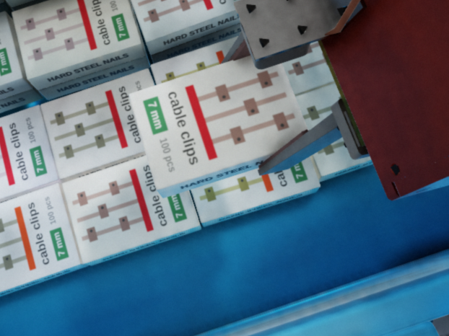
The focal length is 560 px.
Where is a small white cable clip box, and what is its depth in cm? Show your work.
Position in the image: (234, 135)
Opposite edges: (143, 146), (295, 98)
Size in pixels = √((295 - 143)² + (146 - 98)²) = 159 px
Real size ≈ 9.2 cm
Distance = focal length × real size / size in pixels = 560 × 9.2 / 159 = 32.4 cm
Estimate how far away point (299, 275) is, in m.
0.437
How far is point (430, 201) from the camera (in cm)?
44.0
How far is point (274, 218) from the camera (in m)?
0.451
